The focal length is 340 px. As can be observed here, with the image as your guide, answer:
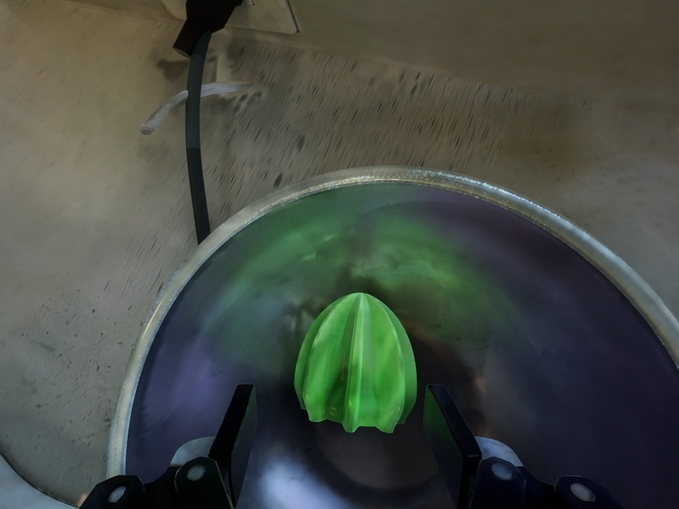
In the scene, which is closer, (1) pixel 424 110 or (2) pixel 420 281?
(2) pixel 420 281

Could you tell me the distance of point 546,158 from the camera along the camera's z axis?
0.666 ft

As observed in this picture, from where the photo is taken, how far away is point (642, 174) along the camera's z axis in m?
0.19

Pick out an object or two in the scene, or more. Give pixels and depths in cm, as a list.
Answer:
- power cord (216, 9): 20.2 cm
- green lemon reamer (349, 334): 15.5 cm

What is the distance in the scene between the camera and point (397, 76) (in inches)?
9.17

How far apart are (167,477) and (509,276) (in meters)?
0.15

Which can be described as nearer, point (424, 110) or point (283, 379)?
point (283, 379)

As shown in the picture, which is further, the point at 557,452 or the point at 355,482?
the point at 355,482

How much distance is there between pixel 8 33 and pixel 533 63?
47.3 centimetres

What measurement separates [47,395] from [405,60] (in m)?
0.33

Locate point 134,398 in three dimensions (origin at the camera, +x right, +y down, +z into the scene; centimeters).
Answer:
(-8.1, 5.6, 12.9)

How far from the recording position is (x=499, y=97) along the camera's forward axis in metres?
0.22

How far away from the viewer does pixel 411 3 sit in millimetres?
187

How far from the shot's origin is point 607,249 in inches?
4.49

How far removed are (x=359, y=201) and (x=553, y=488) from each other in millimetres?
113

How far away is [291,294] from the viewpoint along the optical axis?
0.18 m

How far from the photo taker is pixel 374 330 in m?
0.16

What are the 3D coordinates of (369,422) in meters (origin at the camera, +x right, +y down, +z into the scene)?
(0.012, 0.069, 0.141)
